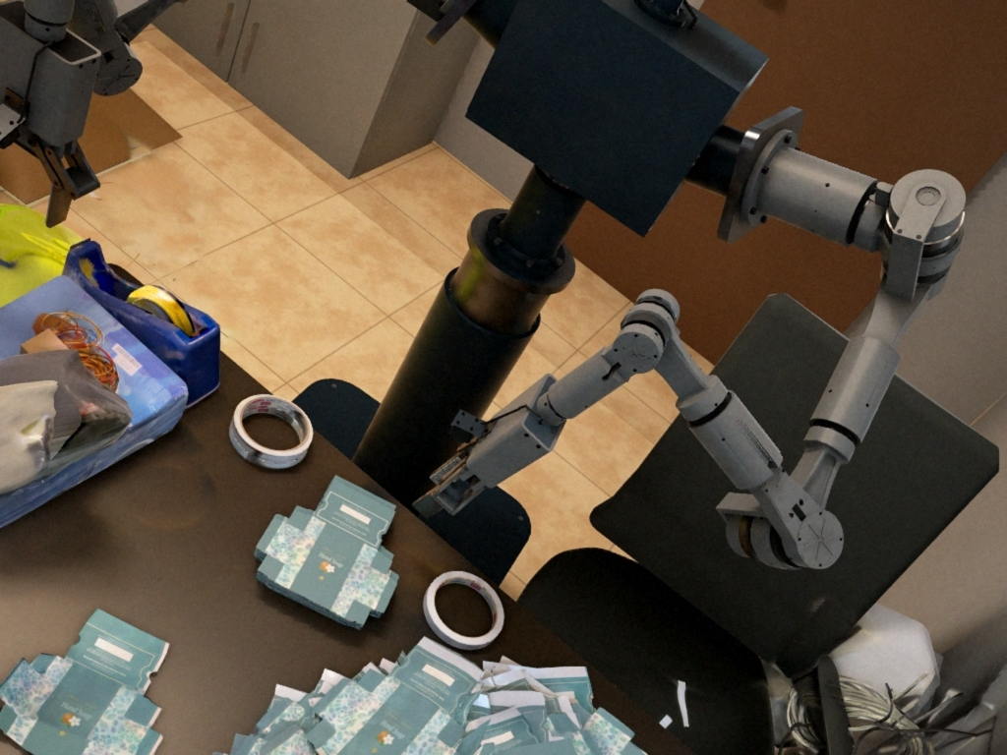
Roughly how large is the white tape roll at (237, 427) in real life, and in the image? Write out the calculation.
Physical span ≈ 9.6 cm
Edge pixels: (235, 410), (308, 447)
Apparent span = √((308 - 235)² + (447 - 410)²) = 82 px
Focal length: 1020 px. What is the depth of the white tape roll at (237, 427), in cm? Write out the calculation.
Depth = focal length × physical span / apparent span = 1020 × 9.6 / 82 = 119.4 cm
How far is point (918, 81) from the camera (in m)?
2.529
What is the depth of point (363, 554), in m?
1.118
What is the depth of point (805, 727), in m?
1.654
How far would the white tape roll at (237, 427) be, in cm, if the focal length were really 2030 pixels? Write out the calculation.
Depth = focal length × physical span / apparent span = 2030 × 9.6 / 82 = 237.7 cm
